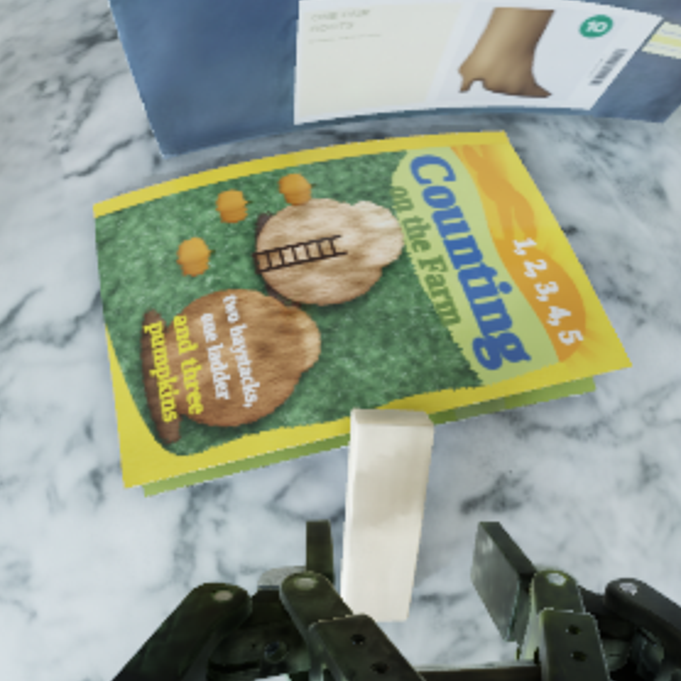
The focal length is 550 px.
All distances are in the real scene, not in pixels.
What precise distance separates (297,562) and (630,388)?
167mm

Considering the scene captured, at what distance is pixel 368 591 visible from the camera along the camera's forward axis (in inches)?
6.98

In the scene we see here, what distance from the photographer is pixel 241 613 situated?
4.03 inches

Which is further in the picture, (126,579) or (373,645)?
(126,579)

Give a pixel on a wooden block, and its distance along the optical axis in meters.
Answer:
(373, 525), 0.172 meters

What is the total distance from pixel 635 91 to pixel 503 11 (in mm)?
108

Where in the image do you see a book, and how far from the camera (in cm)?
(314, 292), 21.0 cm

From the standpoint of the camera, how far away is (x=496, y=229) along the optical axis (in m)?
0.23

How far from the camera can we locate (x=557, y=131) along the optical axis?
0.27 m

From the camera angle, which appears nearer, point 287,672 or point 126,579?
point 287,672

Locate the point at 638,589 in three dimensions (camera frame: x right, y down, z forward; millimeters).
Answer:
(75, 56, 112)

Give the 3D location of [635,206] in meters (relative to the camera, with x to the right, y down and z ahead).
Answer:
(0.149, -0.079, 0.259)

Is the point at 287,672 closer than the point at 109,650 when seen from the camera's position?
Yes

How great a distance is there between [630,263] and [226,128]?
0.20m

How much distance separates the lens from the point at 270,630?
105 mm

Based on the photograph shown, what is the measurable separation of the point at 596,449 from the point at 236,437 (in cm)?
15.2

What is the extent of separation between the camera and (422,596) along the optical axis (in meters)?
0.20

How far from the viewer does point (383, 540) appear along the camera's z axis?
0.569 feet

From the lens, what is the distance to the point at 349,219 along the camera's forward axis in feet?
0.74
